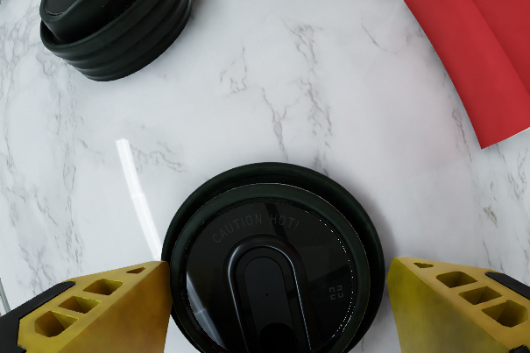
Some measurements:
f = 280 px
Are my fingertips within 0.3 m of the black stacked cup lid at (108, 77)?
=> Yes
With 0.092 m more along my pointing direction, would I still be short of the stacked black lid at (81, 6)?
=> No
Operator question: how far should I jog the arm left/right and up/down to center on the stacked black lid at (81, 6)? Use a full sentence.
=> To face the stacked black lid at (81, 6) head-on, the hand should translate 0.090 m to the left and 0.104 m up.
